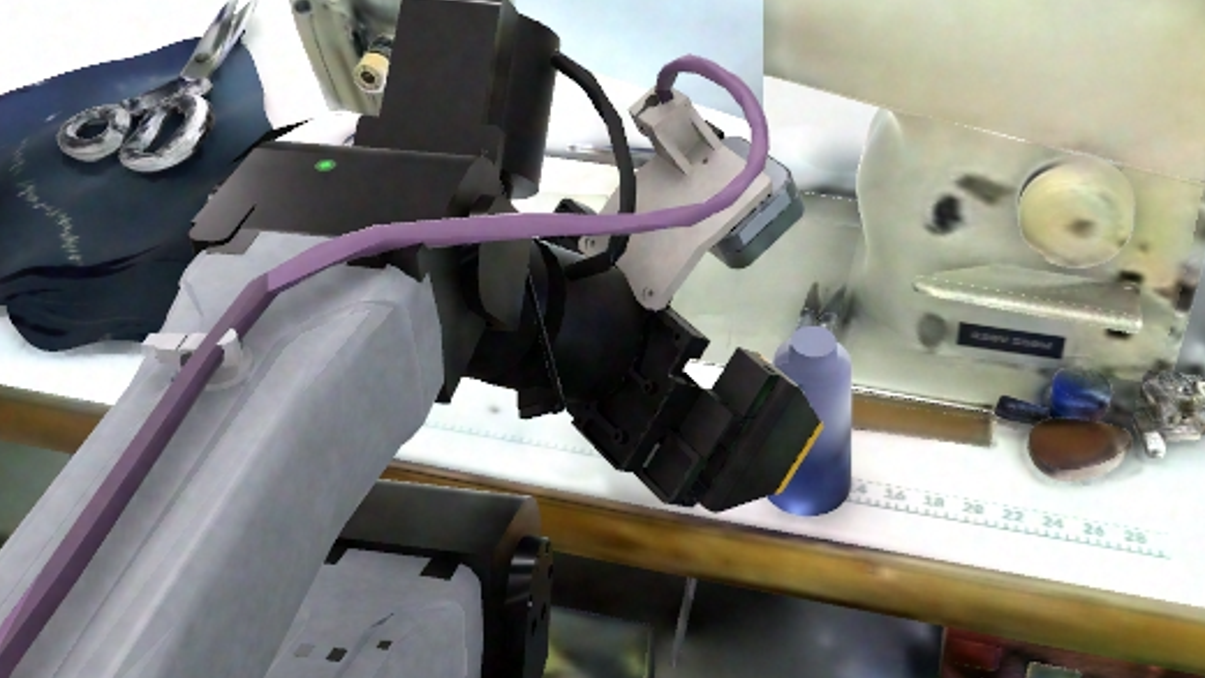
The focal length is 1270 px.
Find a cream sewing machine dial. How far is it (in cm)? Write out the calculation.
Location: (1074, 218)
Edge pixels: (1017, 211), (1132, 211)
Size in pixels = 1132 - 1017 = 115 px
Real size ~ 5.7 cm
Depth = focal length * real size / size in pixels = 1270 * 5.7 / 115 = 62.9 cm
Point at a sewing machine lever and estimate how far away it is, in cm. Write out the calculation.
Location: (1102, 301)
Edge pixels: (938, 273), (1139, 309)
Size in pixels = sqrt((1139 - 938)**2 + (309 - 273)**2) = 204 px
Real size ~ 10.6 cm
Depth = focal length * real size / size in pixels = 1270 * 10.6 / 204 = 66.0 cm
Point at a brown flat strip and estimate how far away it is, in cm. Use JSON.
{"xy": [942, 429], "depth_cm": 69.7}
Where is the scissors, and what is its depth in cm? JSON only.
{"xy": [188, 86], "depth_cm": 96.0}
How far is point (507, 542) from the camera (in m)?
0.440
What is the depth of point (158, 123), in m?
0.924
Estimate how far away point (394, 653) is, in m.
0.376
